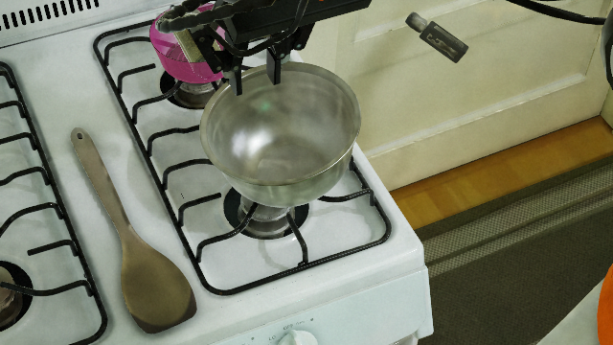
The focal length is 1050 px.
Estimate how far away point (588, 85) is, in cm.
250.4
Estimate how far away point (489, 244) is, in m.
2.341
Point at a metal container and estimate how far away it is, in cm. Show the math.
Position in the image: (288, 146)
Edge pixels: (230, 183), (338, 75)
Size in pixels = √((338 − 230)² + (183 − 75)²) = 153 px
Real size ≈ 17.3 cm
Depth = focal length × real size / size in pixels = 1050 × 17.3 / 153 = 118.7 cm
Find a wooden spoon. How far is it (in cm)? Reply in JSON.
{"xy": [157, 288], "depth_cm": 113.1}
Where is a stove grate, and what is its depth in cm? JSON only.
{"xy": [198, 161], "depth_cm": 122.3}
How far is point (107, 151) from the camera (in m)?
1.266
